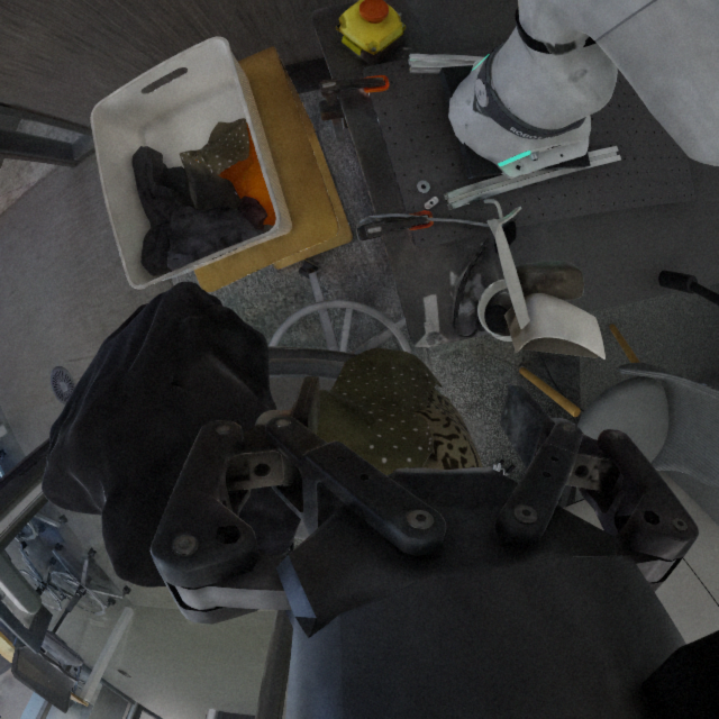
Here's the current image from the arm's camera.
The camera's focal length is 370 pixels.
[request] What is the distance between the dark green dotted cloth at column 229, row 152 and the white box at column 124, row 120, measured point to point in mm?
[reply] 278 mm
[request] The dark green dotted cloth at column 229, row 152 vs the yellow emergency stop button at column 385, row 30: how much deeper into the scene is the first in mm?
[reply] 181 mm
[request] Give me the range from the camera to the black cloth at column 167, row 220. Give it in mm.
[reply] 601 mm
[request] distance camera the white box at column 124, row 120
Give it in mm.
[reply] 531 mm
